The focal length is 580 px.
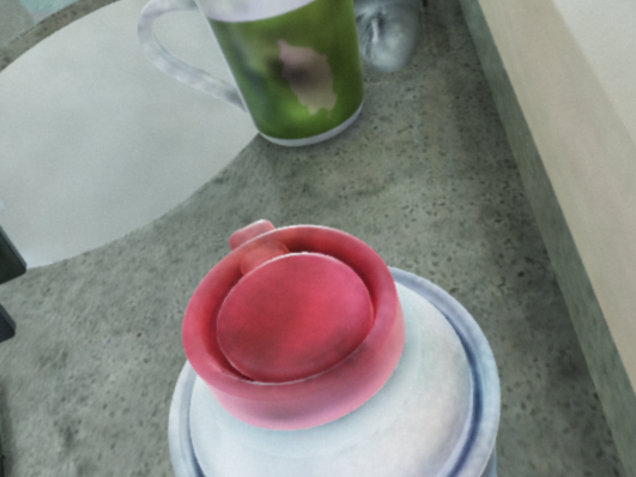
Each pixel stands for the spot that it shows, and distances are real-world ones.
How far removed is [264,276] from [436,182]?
232 millimetres

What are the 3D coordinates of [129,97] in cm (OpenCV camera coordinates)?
(-21.7, -16.2, 66.2)

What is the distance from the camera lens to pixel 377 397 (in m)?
0.089

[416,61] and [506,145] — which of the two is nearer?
[506,145]

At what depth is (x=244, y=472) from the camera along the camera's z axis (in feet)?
0.300

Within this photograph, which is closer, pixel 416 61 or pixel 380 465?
pixel 380 465

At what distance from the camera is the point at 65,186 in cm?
58.4

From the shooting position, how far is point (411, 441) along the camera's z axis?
9.0 centimetres

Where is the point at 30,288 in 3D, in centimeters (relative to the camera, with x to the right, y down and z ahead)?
(-16.5, 2.9, 32.8)

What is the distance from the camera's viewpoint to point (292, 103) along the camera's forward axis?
330 millimetres

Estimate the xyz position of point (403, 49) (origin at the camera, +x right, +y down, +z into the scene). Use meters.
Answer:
(0.057, -0.126, 0.387)

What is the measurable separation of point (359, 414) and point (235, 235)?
0.122 feet

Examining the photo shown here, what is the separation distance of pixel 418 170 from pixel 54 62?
492 millimetres

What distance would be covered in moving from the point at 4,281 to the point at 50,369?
0.050 m

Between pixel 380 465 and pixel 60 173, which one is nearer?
pixel 380 465

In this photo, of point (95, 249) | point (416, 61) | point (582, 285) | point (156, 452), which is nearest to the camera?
point (582, 285)

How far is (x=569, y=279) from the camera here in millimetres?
230

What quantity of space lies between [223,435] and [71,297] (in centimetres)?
25.2

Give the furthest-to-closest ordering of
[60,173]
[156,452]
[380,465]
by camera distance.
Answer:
[60,173]
[156,452]
[380,465]

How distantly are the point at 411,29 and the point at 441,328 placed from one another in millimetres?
340

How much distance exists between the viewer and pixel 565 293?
0.785 ft

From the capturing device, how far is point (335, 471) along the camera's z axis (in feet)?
0.285

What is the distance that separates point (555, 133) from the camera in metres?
0.170
